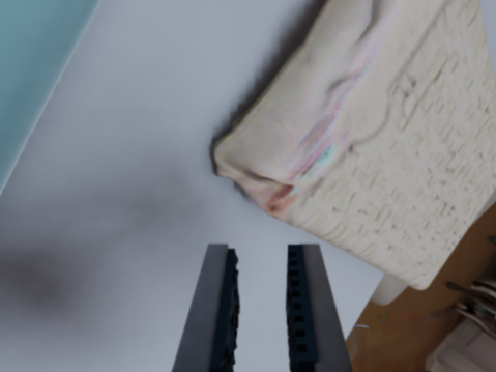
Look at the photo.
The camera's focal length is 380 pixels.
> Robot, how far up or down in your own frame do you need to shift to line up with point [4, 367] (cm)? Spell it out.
Five centimetres down
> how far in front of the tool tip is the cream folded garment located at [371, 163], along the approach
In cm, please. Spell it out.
Nine centimetres
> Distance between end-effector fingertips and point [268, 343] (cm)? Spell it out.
Sixteen centimetres
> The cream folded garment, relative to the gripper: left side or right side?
Right
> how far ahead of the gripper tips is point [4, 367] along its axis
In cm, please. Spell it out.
One centimetre
